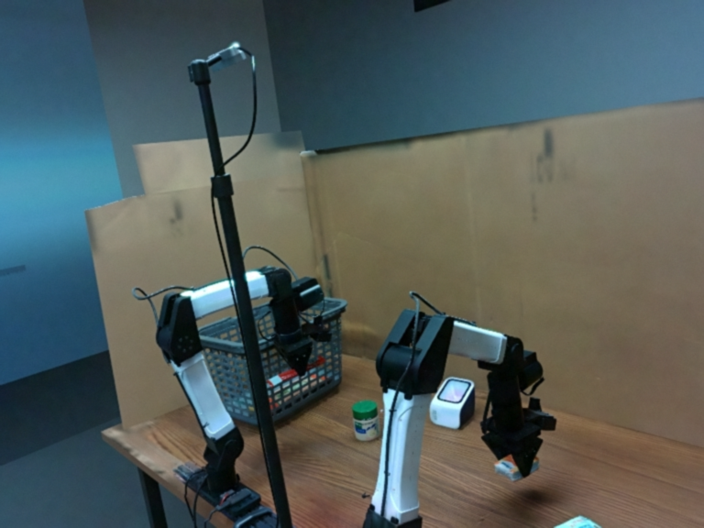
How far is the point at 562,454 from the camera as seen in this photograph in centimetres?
126.1

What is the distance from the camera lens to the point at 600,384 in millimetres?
1359

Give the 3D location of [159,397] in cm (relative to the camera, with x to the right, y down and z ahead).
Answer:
(-60.2, 41.8, 172.1)

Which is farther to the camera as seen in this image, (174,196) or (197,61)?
(174,196)

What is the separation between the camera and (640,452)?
1.231 metres

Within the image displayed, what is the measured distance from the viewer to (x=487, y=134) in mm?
1421

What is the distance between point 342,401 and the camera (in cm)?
166.5

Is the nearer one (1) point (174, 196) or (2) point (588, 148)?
(2) point (588, 148)

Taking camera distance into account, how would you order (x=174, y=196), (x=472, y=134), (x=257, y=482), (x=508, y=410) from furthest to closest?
1. (x=174, y=196)
2. (x=472, y=134)
3. (x=257, y=482)
4. (x=508, y=410)

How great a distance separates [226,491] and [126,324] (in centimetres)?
67.0

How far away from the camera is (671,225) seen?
3.831ft

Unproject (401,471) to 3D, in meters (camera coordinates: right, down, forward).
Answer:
(0.076, 0.316, 0.836)

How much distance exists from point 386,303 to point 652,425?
847 millimetres

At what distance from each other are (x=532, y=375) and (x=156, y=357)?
3.774 ft

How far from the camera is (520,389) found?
1074 mm

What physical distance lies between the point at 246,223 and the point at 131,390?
637mm

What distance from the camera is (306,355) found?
132.6 cm
